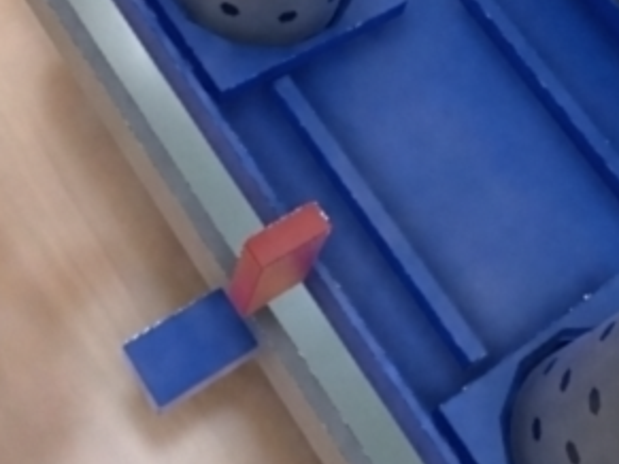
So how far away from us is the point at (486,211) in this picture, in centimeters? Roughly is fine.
30 cm

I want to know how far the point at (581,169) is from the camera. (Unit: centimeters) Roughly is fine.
31 cm

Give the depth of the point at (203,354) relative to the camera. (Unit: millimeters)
292 mm

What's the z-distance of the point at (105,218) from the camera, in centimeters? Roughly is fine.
34 cm

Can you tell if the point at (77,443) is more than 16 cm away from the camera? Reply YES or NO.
YES

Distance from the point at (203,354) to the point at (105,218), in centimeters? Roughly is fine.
8 cm

